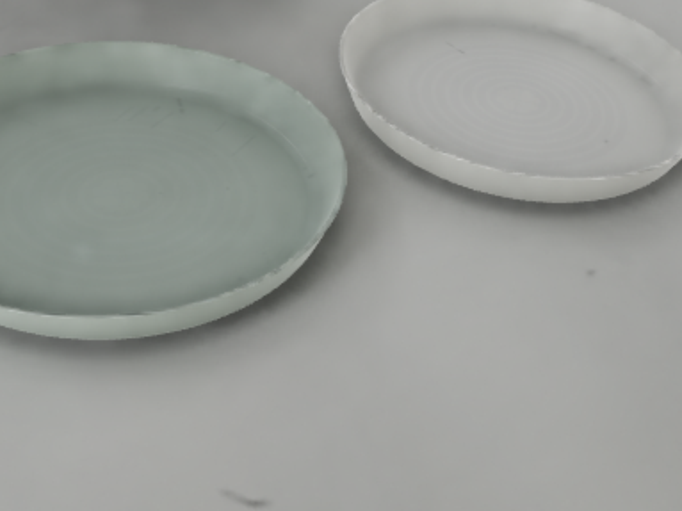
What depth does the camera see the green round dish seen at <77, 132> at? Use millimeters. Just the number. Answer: 445
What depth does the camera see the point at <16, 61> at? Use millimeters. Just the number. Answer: 455
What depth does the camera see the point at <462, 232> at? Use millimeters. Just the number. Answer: 419
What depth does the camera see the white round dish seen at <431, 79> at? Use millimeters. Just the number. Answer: 505
